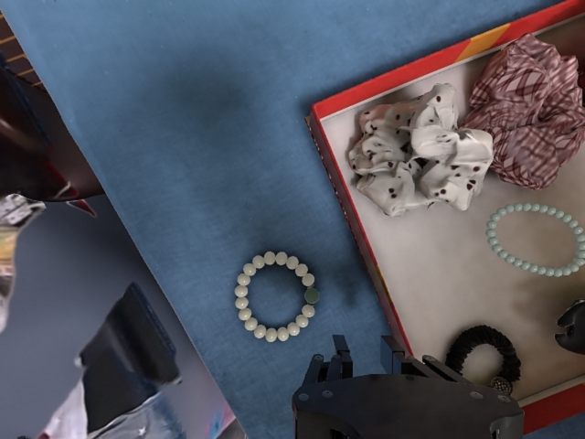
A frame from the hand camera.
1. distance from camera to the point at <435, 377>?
approximately 0.139 m
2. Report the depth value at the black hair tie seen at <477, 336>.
approximately 0.219 m
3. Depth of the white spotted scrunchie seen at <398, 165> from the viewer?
approximately 0.192 m
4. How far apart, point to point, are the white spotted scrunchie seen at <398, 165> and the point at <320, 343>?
approximately 0.148 m
